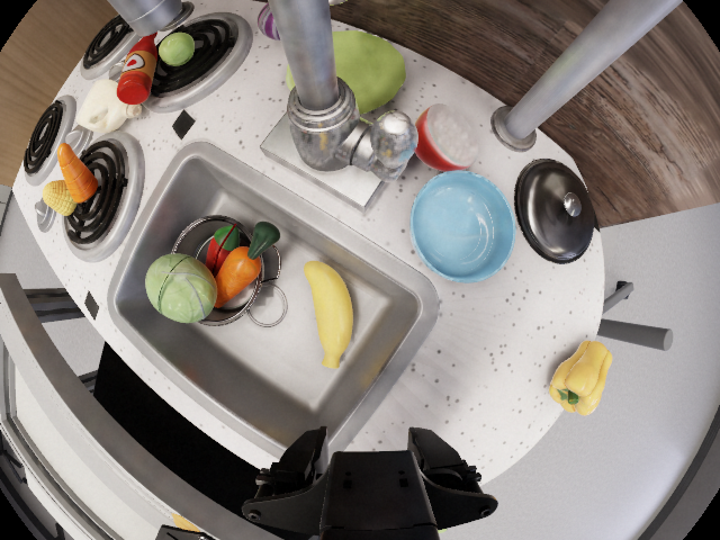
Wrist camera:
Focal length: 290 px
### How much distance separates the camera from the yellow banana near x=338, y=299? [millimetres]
239 mm.

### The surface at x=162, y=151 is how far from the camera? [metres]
0.208 m.

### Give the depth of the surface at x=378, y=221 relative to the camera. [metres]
0.207 m.

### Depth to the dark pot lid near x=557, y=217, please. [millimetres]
195 mm.

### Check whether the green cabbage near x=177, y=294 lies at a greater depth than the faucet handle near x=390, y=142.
Yes.

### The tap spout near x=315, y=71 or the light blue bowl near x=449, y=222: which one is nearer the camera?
The tap spout.

